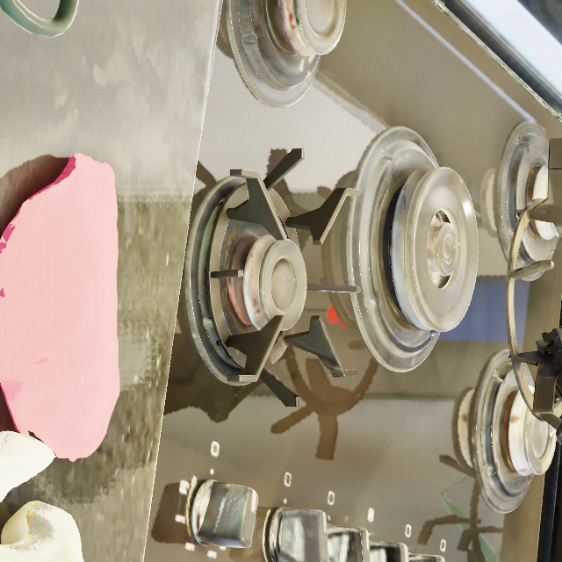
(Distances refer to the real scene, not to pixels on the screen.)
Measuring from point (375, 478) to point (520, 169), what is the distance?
1.261 ft

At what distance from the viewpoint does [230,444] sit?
1551mm

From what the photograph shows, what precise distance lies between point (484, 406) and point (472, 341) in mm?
60

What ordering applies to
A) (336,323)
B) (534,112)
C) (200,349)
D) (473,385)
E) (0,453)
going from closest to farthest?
1. (0,453)
2. (200,349)
3. (336,323)
4. (473,385)
5. (534,112)

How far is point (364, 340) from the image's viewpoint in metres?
1.741

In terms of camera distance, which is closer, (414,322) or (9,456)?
(9,456)

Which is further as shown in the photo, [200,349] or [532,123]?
[532,123]

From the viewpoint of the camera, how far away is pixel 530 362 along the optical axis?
68.38 inches

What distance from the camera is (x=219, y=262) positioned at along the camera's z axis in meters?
1.508

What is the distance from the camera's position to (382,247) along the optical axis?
175.0 cm

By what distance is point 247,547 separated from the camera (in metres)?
1.499

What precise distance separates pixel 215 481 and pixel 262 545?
0.321 ft

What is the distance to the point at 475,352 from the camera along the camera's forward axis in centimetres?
193.8

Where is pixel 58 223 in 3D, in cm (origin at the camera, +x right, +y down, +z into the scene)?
(-12.8, -3.3, 125.8)

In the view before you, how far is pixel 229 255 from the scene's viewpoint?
1531mm

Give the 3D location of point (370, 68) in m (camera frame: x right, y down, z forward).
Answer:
(0.071, -0.170, 1.753)

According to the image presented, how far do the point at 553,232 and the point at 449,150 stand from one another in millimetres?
180
